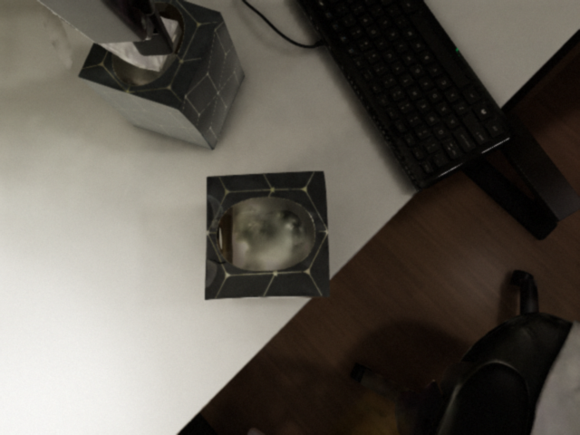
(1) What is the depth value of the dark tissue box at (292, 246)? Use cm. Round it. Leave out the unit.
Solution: 41
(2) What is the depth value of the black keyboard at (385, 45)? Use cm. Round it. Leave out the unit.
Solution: 53
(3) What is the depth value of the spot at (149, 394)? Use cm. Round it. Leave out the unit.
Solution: 50
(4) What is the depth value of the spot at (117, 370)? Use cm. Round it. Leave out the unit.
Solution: 51
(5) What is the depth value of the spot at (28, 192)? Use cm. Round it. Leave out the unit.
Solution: 55
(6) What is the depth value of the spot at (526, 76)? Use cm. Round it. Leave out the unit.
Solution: 54
